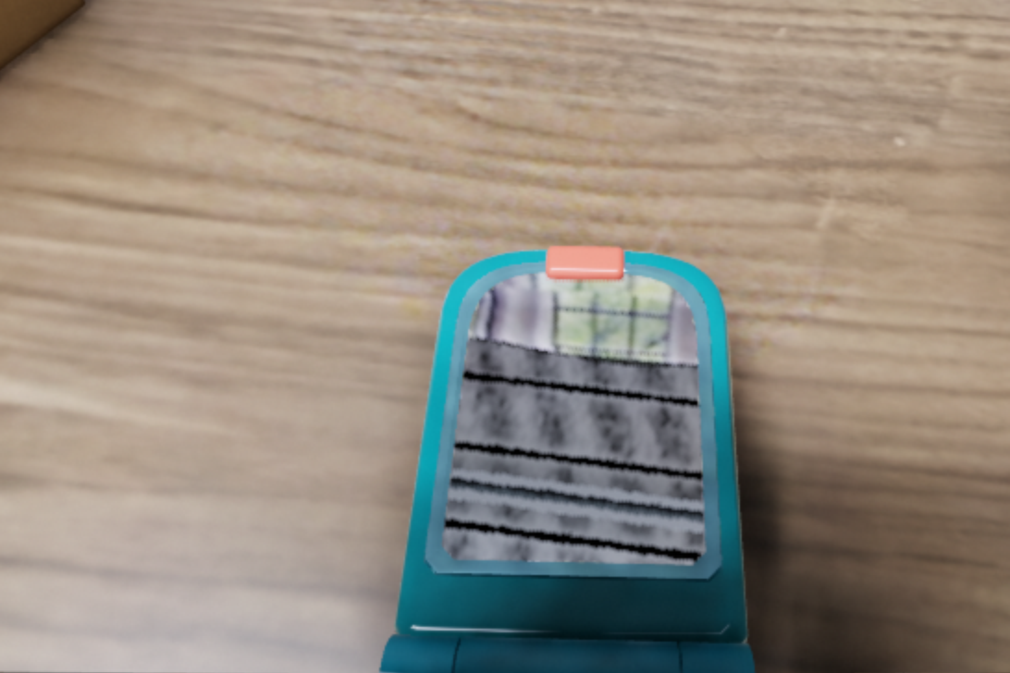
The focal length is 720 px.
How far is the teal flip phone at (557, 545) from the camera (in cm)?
10.7
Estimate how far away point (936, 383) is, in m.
0.144
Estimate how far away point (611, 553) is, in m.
0.106
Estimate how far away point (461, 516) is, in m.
0.109
